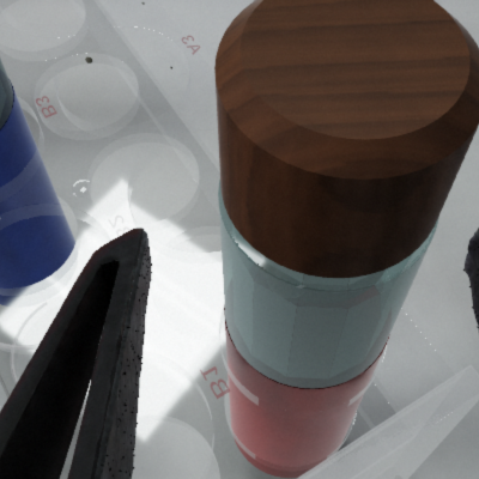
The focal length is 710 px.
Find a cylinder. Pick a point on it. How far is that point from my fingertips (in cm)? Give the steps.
Where the fingertips would meet: at (313, 255), depth ≈ 12.1 cm
Cylinder: at (333, 125), depth ≈ 6.3 cm
Ahead = object depth - fingertip depth = 6.3 - 12.1 = -5.8 cm
Right of the fingertips ≈ -0.3 cm
Down from the fingertips ≈ -1.3 cm
Straight-line distance = sqrt(ahead^2 + right^2 + down^2) = sqrt((-5.8)^2 + (-0.3)^2 + (-1.3)^2) = 6.0 cm
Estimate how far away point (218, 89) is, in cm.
6.8
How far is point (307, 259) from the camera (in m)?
0.077
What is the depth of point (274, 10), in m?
0.070
